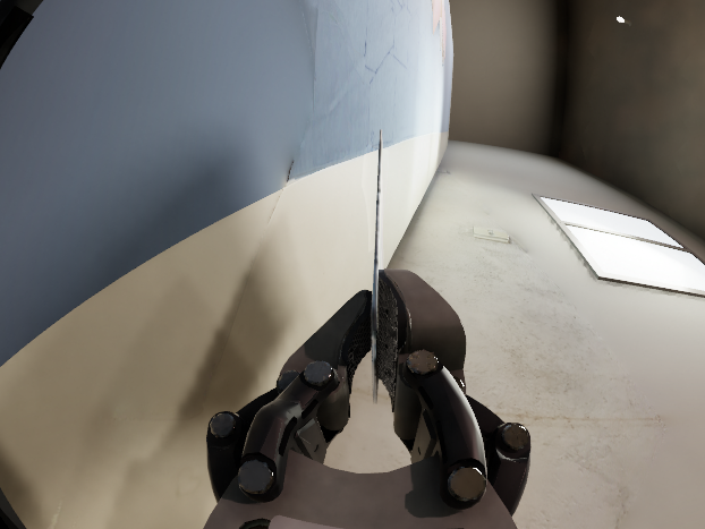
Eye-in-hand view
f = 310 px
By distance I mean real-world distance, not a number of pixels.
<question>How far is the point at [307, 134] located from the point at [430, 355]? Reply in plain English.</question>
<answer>Straight line: 0.207 meters.</answer>
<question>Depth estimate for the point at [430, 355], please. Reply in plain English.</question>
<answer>Around 0.076 meters.</answer>
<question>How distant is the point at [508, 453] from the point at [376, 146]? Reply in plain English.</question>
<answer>I get 0.432 meters.</answer>
